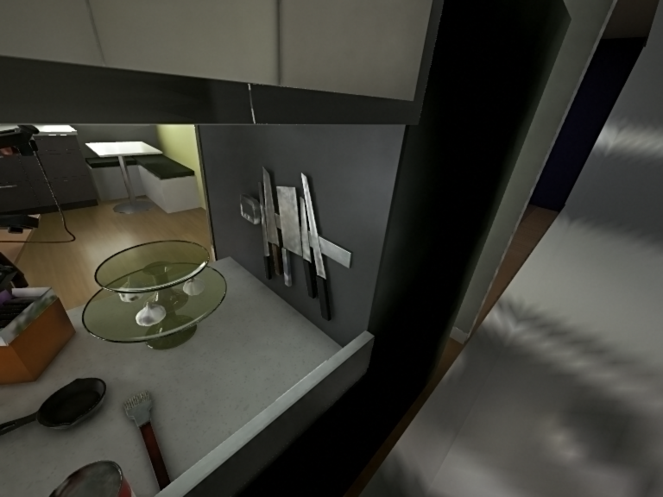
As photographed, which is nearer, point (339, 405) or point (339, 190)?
point (339, 190)

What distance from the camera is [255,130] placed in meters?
0.680

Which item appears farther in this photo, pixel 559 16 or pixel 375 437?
pixel 375 437

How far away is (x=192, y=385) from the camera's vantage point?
57.2 centimetres

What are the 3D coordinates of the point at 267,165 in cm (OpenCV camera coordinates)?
(-16.1, -20.9, 68.9)

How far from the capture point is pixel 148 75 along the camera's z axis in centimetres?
16.8

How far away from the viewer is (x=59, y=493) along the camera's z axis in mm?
325

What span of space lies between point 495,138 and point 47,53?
0.938 m

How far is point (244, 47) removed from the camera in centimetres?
47.5

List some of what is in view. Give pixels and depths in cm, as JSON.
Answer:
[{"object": "orange box", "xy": [47, 332], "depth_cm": 58.3}, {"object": "kitchen knife", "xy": [318, 260], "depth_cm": 63.8}, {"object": "cleaver", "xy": [285, 198], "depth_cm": 65.7}, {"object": "pastry brush", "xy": [161, 474], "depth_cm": 43.0}, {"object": "small black pan", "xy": [51, 412], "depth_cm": 49.7}, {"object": "large green glass cake stand", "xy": [177, 328], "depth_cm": 55.7}]

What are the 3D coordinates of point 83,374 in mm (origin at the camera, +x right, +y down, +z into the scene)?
(-520, 263, 575)

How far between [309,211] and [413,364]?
2.895ft

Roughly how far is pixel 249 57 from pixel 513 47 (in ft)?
1.933

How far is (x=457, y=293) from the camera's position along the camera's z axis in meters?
1.243

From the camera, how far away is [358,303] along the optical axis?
1.966ft

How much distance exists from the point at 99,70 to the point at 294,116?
0.139 metres

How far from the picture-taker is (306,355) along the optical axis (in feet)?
2.165

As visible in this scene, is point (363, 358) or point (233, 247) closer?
point (363, 358)
